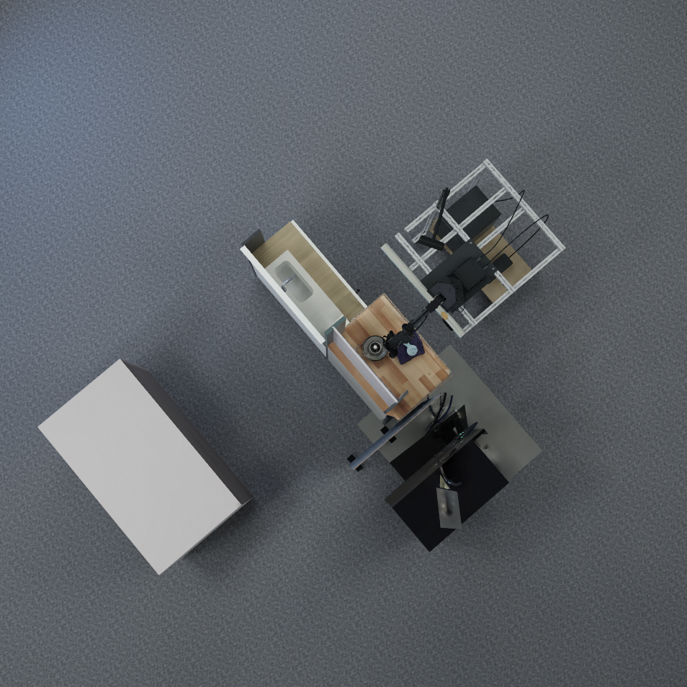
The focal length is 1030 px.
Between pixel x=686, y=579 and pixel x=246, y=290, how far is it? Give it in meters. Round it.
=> 2.3
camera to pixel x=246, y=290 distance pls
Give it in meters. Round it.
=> 4.5
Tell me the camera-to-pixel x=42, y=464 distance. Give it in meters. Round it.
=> 4.4
